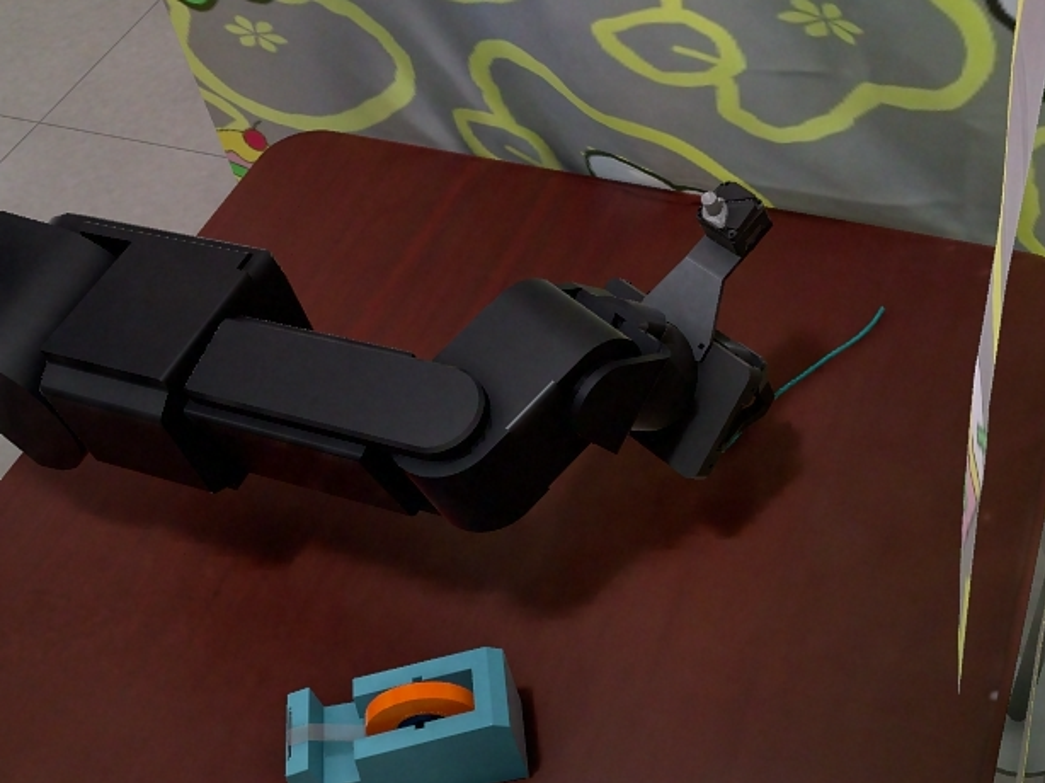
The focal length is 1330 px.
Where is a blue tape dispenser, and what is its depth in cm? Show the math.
Position in the image: (462, 760)
Edge pixels: (285, 752), (522, 709)
Span in the image = √((522 − 285)² + (752 − 709)²) = 241 px
Actual span ≈ 11.2 cm
Distance from the camera = focal length × actual span ÷ span in the image = 1330 × 11.2 ÷ 241 = 61.8 cm
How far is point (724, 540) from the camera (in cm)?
74.5
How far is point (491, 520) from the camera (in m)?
0.60
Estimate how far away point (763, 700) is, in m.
0.68
